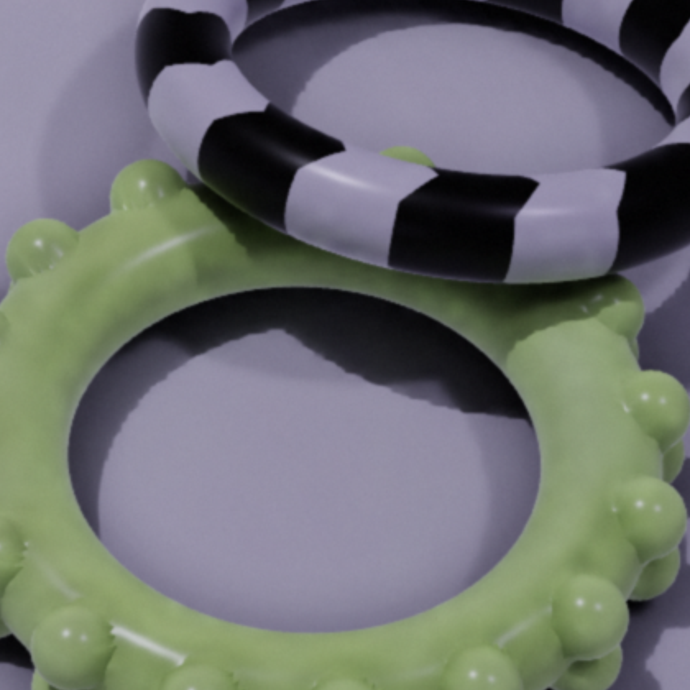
Prompt: At what distance from the camera does point (656, 56) appear (centimeters)?
Response: 37.0

Prompt: From point (493, 230), how far is point (183, 676) (centimeters)?
Response: 4.9

Prompt: How far is point (245, 557) from me, looking through this camera (centimeters)?
Response: 34.2

Prompt: From where this photo was taken, how far away is point (33, 639) (centimeters)?
Response: 32.1

Prompt: camera to point (296, 214) distance pls
[centimeters]
Response: 34.0

Prompt: Next, the distance between point (245, 557) and point (296, 214). [centimeters]
Response: 3.1

